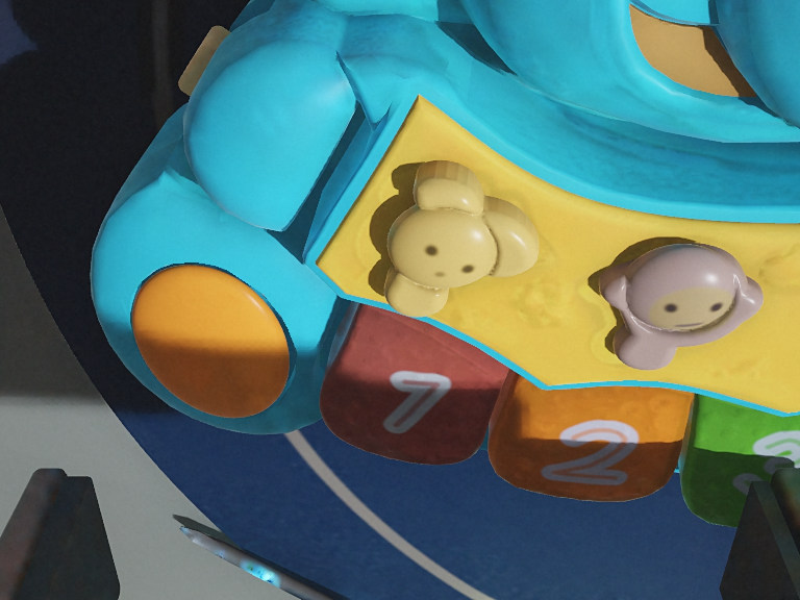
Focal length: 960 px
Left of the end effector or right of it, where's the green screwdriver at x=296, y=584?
left
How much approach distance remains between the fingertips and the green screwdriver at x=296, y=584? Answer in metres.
0.045 m
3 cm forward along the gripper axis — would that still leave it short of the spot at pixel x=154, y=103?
yes
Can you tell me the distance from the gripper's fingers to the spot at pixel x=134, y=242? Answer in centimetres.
5.0 cm
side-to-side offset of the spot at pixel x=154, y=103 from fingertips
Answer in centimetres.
left by 3.8 cm
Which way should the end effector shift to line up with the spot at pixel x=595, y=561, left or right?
right
